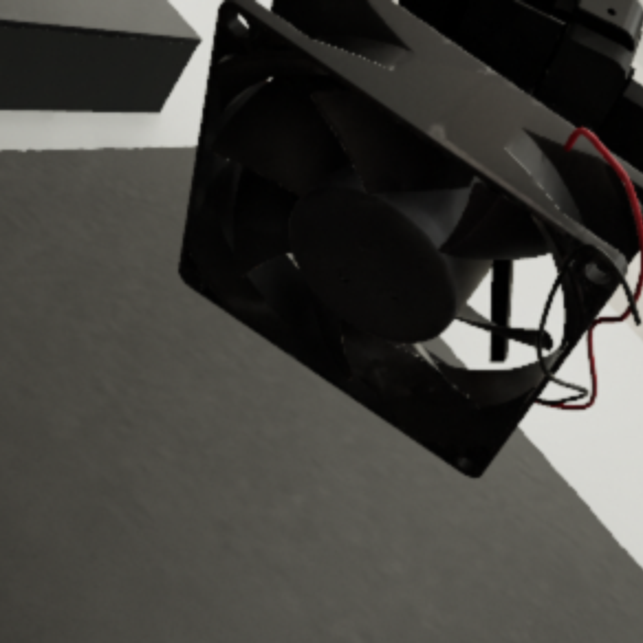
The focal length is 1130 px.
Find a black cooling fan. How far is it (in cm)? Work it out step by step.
Pixel: (335, 113)
Endpoints: (205, 89), (591, 345)
Size in pixels = sqrt((591 - 205)^2 + (345 - 89)^2) = 463 px
True size ≈ 9.5 cm
Depth = focal length * true size / size in pixels = 1130 * 9.5 / 463 = 23.2 cm
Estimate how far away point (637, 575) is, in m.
0.631
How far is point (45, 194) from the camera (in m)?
0.532
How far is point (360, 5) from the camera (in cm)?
22.1
